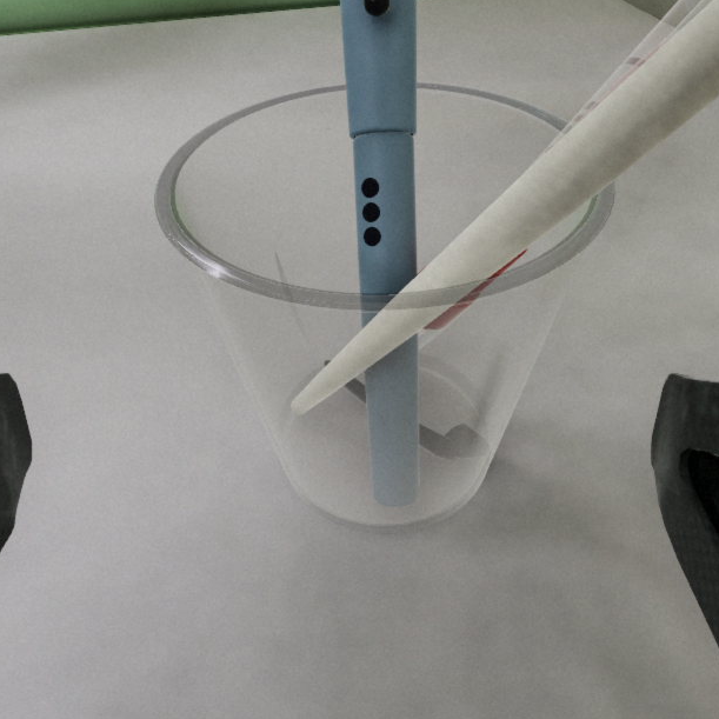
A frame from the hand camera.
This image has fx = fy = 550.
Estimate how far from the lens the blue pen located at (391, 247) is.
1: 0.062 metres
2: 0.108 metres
2: 0.108 metres
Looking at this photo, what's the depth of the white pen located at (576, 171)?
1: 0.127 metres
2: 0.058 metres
2: 0.058 metres
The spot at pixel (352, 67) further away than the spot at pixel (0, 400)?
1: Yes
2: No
1: Yes
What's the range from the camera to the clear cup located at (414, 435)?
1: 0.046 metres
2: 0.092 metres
2: 0.092 metres
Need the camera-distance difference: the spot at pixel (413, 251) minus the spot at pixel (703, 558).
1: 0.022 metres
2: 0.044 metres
2: 0.044 metres
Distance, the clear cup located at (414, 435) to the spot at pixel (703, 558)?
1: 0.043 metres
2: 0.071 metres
1: 0.043 metres
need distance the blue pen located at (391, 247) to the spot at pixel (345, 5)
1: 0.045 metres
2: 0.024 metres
1: 0.045 metres
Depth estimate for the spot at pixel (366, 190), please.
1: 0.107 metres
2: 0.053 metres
1: 0.107 metres
